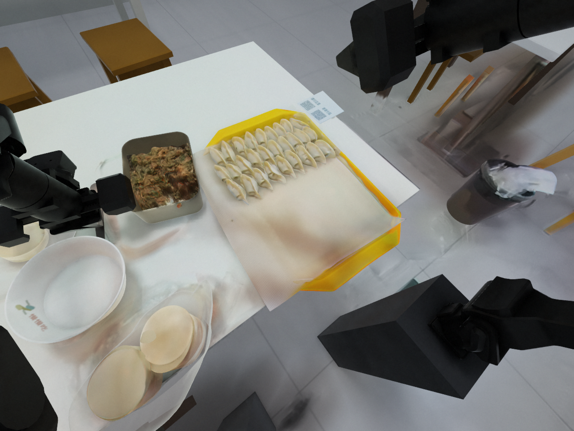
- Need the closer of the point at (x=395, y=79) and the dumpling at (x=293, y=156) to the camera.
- The point at (x=395, y=79) is nearer.
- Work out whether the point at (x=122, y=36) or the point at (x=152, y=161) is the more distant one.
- Probably the point at (x=122, y=36).
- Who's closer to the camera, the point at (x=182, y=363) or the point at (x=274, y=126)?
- Looks like the point at (x=182, y=363).
